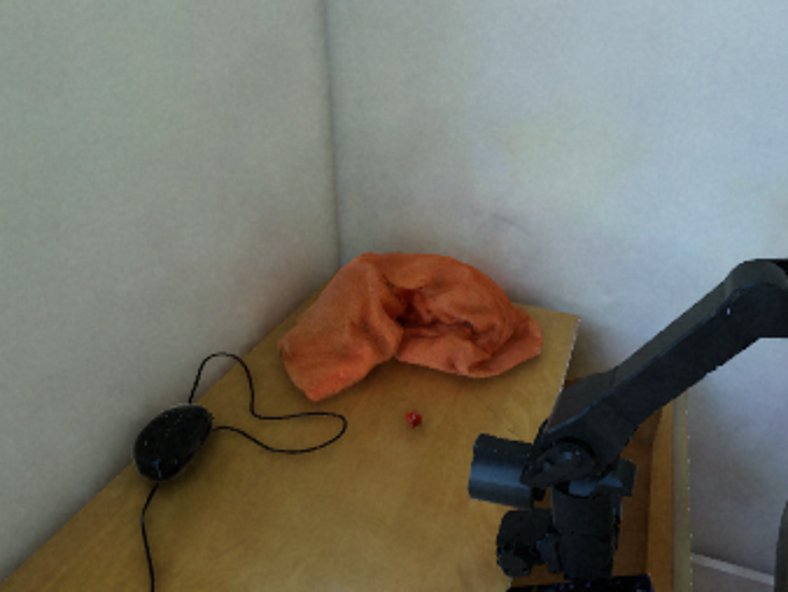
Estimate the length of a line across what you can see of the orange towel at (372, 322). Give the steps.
True span ≈ 36.0 cm
Edges: (284, 334), (510, 304)
Apparent span = √((510 − 284)² + (334 − 304)²) = 228 px
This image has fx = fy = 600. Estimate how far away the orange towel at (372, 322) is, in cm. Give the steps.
Depth = focal length × true span ÷ apparent span = 600 × 36.0 ÷ 228 = 94.7 cm
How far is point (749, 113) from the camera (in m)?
0.884
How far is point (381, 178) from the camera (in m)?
1.132
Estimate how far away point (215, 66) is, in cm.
77.7
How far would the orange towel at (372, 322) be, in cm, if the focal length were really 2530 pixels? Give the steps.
Depth = focal length × true span ÷ apparent span = 2530 × 36.0 ÷ 228 = 399.5 cm
